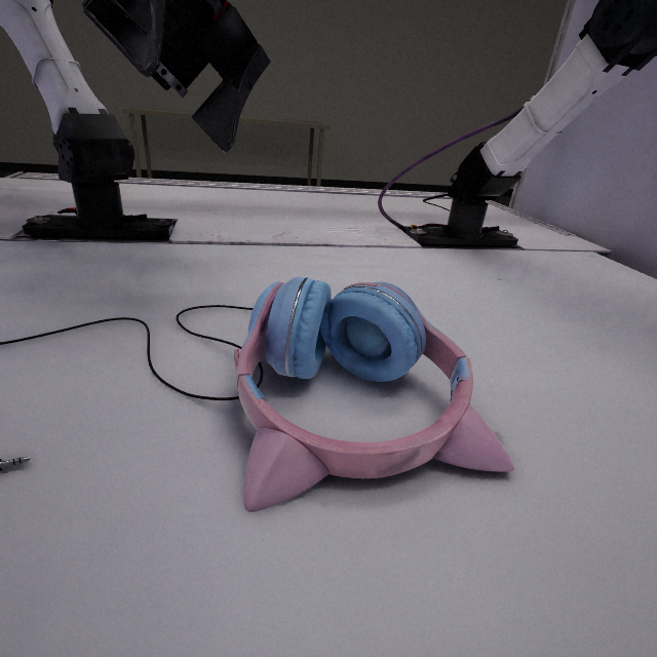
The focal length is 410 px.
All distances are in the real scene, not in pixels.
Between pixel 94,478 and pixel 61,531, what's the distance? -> 3.4 cm
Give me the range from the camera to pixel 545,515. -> 24.8 cm
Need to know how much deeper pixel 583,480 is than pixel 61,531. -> 6.0 cm
